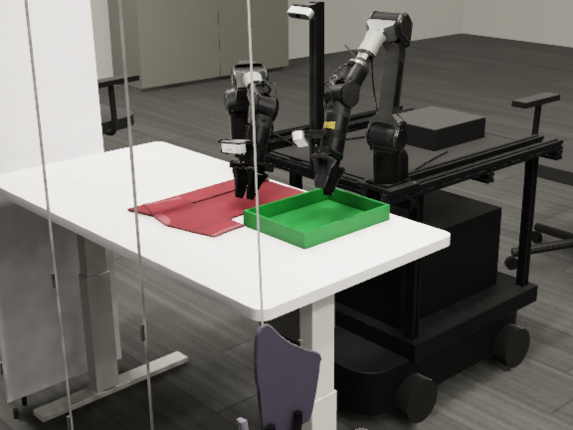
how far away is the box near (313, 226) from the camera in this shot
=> 2.10 m
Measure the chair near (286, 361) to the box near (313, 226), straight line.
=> 0.51 m
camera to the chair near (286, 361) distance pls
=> 1.65 m
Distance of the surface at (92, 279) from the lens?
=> 2.68 m
